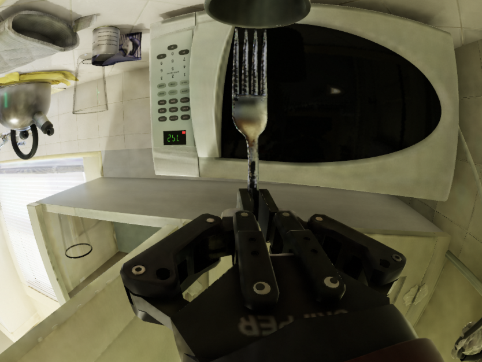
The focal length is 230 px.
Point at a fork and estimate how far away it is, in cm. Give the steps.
Pixel: (247, 109)
Edge pixels: (236, 128), (265, 128)
Size in pixels = 265 - 236 = 29 px
True size ≈ 2.1 cm
Depth = focal length * true size / size in pixels = 230 * 2.1 / 29 = 16.7 cm
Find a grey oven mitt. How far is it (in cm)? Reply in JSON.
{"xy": [21, 50], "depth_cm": 20.6}
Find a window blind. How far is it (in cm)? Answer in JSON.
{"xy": [28, 185], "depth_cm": 93.3}
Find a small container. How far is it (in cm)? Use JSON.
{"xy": [129, 45], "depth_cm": 34.8}
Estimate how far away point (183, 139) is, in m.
0.32
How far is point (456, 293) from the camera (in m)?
0.22
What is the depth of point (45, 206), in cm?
48.1
